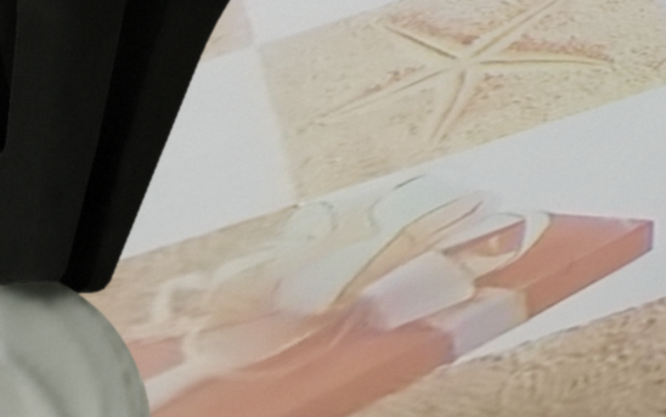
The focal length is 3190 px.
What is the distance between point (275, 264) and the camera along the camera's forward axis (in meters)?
0.485

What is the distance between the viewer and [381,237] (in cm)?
48.3

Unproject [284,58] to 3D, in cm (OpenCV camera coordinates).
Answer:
(-0.8, -2.6, 55.1)

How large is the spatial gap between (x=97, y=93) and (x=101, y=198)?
16 millimetres

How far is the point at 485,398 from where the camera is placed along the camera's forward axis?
16.98 inches

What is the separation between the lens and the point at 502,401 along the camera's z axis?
0.429 metres

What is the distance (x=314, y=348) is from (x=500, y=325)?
2.8 cm

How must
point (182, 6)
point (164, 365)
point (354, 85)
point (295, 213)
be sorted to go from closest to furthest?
point (182, 6) → point (164, 365) → point (295, 213) → point (354, 85)

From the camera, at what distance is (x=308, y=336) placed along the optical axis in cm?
46.3

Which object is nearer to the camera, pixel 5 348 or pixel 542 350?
pixel 5 348

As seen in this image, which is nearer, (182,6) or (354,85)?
(182,6)

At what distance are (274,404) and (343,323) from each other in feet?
0.068

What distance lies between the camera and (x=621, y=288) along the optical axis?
17.65 inches

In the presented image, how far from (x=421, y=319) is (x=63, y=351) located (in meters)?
0.098

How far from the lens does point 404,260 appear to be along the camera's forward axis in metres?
0.475

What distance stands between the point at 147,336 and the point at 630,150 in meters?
0.078

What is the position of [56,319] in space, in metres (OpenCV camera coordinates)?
(-0.032, 0.013, 0.373)

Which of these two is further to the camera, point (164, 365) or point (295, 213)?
point (295, 213)

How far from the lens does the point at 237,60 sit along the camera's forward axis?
55.6 cm

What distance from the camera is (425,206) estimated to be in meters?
0.488

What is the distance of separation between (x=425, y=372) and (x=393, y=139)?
0.252ft

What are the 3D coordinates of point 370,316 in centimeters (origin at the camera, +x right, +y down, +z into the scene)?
(0.5, 1.6, 46.3)

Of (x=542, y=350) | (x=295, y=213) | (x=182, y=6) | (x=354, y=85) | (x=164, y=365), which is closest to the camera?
(x=182, y=6)
